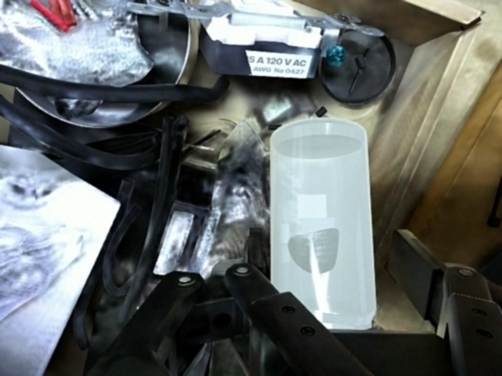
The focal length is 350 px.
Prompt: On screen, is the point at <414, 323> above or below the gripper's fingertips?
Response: Below.

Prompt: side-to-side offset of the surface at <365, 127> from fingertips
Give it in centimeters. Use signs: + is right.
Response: 2.8

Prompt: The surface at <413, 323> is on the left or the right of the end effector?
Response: right

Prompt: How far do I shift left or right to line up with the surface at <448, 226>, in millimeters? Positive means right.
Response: 73

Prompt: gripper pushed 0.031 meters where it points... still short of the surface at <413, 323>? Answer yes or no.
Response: Yes.

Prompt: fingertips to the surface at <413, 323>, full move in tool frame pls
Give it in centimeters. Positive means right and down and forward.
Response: [7.2, 7.9, 4.4]

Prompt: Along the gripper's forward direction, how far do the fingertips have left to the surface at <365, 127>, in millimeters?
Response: 41

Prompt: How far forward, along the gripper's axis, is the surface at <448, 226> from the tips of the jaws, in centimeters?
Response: 2.5

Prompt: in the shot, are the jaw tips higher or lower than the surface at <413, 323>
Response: Higher.

